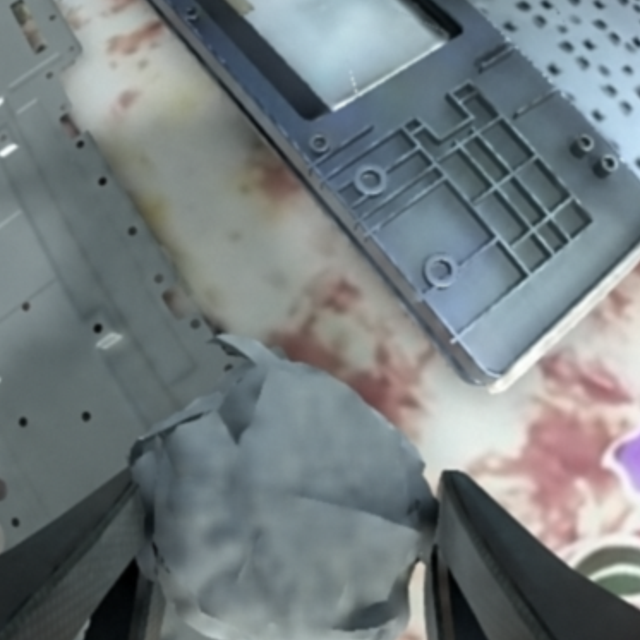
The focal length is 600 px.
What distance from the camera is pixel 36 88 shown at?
180 mm

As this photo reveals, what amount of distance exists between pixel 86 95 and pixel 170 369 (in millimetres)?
99

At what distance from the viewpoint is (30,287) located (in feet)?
0.55

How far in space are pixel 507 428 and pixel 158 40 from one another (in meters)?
0.17

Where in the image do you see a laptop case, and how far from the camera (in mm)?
(422,84), 160 mm

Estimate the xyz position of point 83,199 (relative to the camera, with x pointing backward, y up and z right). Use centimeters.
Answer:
(-17.3, 3.6, -7.3)

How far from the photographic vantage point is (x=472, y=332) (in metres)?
0.14

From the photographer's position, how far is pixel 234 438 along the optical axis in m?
0.08

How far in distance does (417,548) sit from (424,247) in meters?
0.08

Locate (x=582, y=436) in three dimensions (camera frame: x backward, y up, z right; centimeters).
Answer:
(-16.2, -3.5, 7.7)

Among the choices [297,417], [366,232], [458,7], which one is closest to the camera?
[297,417]

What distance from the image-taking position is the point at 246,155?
0.18 m

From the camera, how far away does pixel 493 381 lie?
14.2cm

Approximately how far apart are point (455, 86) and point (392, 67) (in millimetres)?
25

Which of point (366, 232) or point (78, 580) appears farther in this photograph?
point (366, 232)

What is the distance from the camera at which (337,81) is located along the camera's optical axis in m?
0.17

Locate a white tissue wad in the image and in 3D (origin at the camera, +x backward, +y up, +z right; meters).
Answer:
(282, 555), at (-0.079, -0.033, -0.005)

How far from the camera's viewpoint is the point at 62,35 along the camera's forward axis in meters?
0.18

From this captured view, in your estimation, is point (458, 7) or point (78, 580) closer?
point (78, 580)
